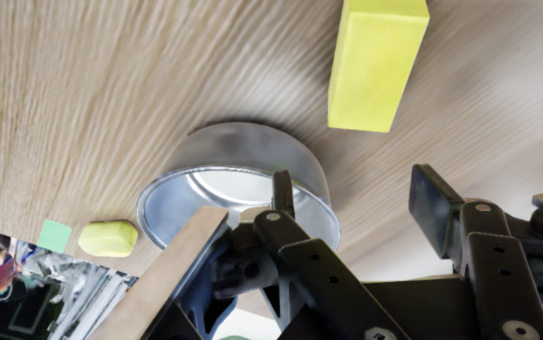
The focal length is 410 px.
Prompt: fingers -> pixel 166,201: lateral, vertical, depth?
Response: left by 10.0 cm, then down by 4.8 cm, then forward by 7.9 cm

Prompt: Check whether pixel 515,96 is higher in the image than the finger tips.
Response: yes

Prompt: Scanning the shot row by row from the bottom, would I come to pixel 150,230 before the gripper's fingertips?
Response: yes

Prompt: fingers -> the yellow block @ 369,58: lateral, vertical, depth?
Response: right by 0.6 cm, then up by 5.1 cm, then forward by 1.0 cm

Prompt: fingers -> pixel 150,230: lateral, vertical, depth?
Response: left by 10.6 cm, then down by 5.6 cm, then forward by 5.7 cm

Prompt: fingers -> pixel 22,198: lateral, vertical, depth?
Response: left by 23.1 cm, then down by 7.3 cm, then forward by 13.6 cm

